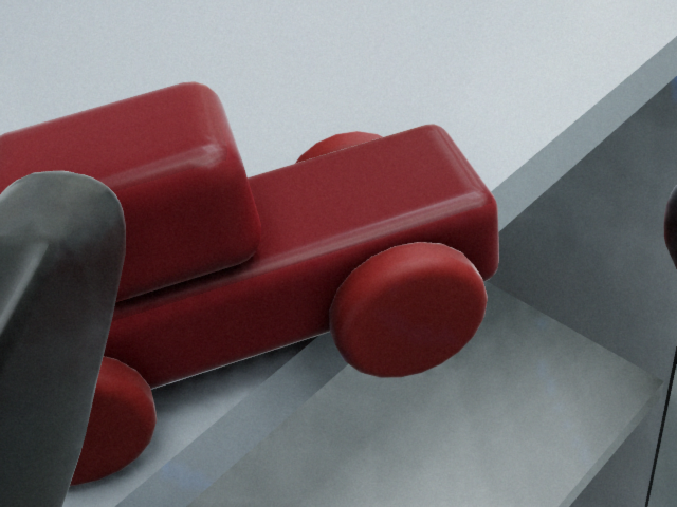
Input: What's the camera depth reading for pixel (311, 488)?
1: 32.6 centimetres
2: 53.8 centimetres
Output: 2
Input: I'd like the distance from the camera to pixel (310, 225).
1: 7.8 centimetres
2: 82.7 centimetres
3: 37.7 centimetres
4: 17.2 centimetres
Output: 4
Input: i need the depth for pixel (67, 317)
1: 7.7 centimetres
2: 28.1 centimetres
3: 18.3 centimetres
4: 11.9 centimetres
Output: 1
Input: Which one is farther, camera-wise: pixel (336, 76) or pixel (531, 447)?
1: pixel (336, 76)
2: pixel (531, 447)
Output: 2
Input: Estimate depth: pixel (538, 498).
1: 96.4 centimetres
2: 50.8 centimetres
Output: 2
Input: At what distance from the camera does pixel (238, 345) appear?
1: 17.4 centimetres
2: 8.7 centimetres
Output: 1
